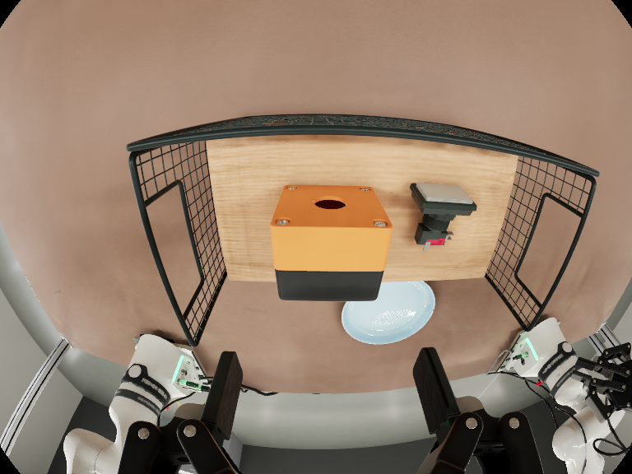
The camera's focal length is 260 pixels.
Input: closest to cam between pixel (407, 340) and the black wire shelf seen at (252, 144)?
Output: the black wire shelf seen at (252, 144)
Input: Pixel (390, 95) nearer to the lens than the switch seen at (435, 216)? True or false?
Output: false
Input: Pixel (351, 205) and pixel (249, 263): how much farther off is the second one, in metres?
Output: 0.076 m
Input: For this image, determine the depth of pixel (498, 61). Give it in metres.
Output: 0.270 m
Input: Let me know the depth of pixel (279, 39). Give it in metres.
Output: 0.278 m
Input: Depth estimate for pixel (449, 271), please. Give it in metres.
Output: 0.255 m
